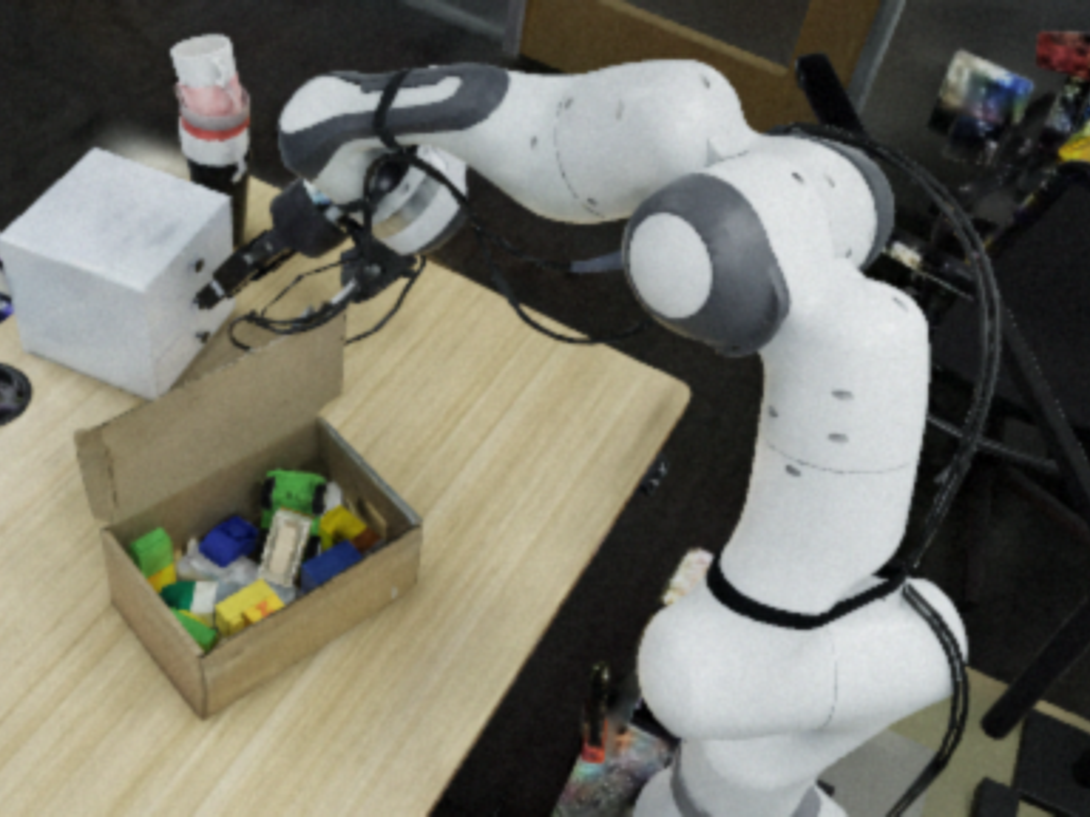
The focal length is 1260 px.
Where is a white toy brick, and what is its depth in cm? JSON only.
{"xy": [282, 551], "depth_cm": 116.1}
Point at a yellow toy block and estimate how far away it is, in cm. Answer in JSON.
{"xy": [228, 617], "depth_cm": 107.0}
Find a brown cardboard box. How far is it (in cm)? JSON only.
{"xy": [183, 435], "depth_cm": 107.9}
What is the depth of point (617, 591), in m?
2.395
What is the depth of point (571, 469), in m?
1.353
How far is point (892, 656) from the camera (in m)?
0.923
